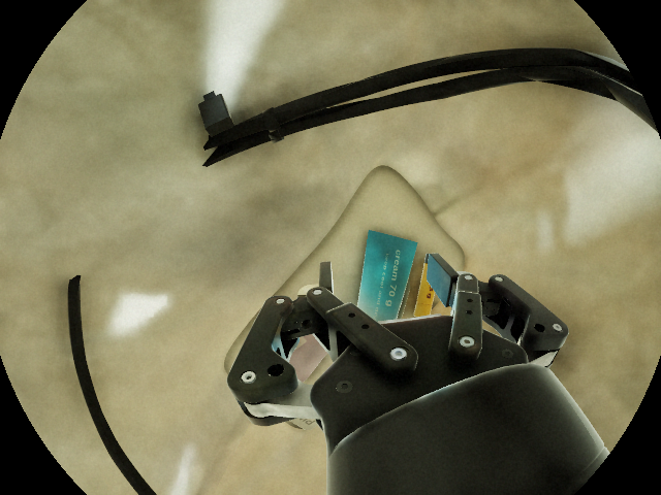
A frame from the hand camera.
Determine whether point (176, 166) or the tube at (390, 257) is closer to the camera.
point (176, 166)

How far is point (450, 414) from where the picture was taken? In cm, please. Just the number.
3.2

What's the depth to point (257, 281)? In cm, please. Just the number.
16.5

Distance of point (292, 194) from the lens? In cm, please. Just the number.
12.3

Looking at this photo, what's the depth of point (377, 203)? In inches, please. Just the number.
9.0

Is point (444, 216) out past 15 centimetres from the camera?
Yes.

